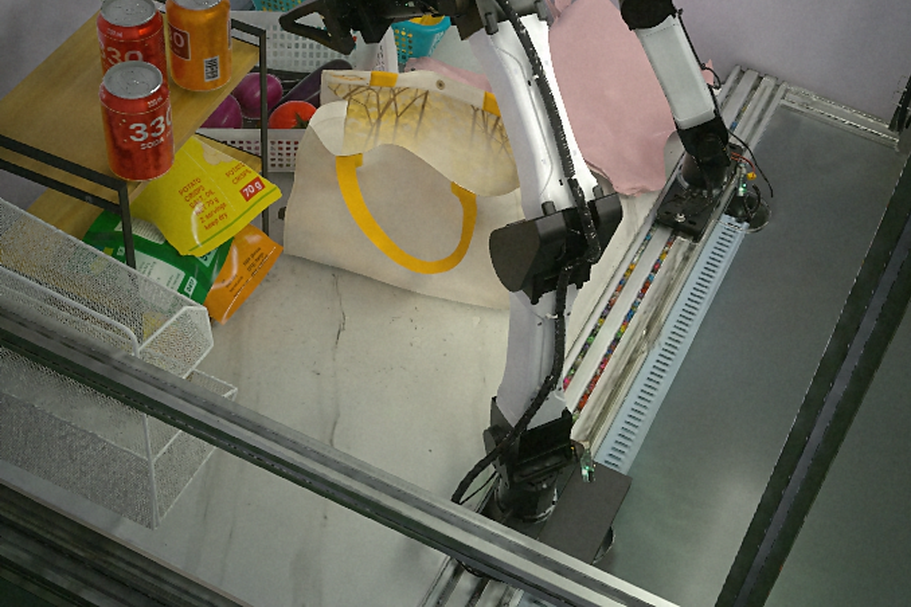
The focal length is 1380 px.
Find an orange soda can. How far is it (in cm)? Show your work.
Pixel: (188, 8)
Opposite edges: (168, 35), (230, 33)
Size in pixels = √((230 − 168)² + (35 − 33)²) = 62 px
Actual size ≈ 6.5 cm
Depth = focal length × actual size / size in pixels = 1380 × 6.5 / 62 = 144.7 cm
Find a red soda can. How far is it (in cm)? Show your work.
Pixel: (122, 110)
Opposite edges: (131, 60), (141, 182)
Size in pixels = √((141 − 131)² + (182 − 60)²) = 122 px
Actual size ≈ 12.3 cm
Depth = focal length × actual size / size in pixels = 1380 × 12.3 / 122 = 139.1 cm
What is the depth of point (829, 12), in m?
2.075
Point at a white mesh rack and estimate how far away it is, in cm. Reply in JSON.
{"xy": [196, 469], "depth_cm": 141.3}
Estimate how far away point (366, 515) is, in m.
1.114
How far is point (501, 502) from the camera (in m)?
1.545
